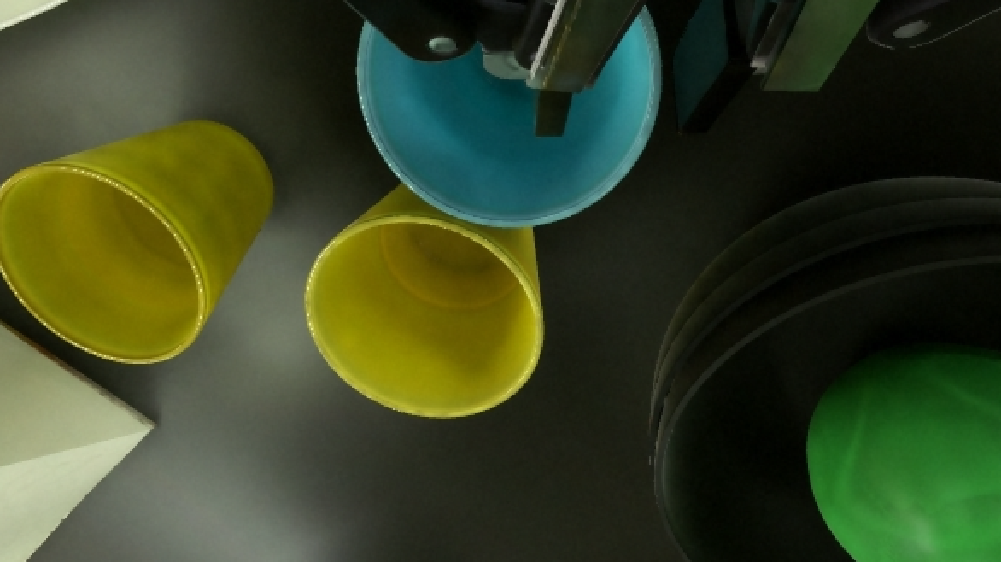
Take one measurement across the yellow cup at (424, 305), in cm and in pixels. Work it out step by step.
True span ≈ 7.6 cm
Edges: (312, 266), (542, 346)
Span in pixels = √((542 - 312)² + (346 - 266)²) = 244 px
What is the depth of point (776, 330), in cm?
24.7
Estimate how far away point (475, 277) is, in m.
0.287
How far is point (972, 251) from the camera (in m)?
0.165
